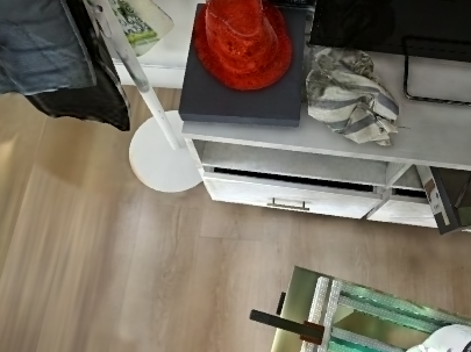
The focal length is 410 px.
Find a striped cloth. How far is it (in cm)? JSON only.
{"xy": [355, 91], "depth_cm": 85.6}
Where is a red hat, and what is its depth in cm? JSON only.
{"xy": [262, 45], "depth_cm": 88.4}
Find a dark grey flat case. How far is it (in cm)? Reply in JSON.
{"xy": [200, 97], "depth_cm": 92.1}
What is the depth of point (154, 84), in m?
1.63
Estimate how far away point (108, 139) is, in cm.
156.2
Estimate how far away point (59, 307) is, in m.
1.35
